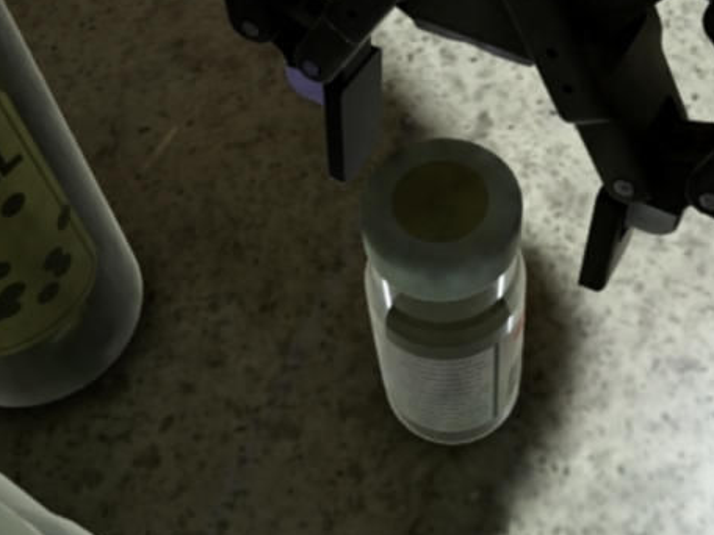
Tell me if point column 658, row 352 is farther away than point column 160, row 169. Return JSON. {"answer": false}
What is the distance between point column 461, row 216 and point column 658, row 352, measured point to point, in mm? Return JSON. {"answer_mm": 134}
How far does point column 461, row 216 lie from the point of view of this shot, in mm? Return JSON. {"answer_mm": 254}
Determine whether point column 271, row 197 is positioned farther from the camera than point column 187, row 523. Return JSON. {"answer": true}
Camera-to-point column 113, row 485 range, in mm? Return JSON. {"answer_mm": 351}
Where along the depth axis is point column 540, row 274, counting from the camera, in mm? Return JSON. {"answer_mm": 375}
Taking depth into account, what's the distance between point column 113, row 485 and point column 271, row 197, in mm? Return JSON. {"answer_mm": 125}
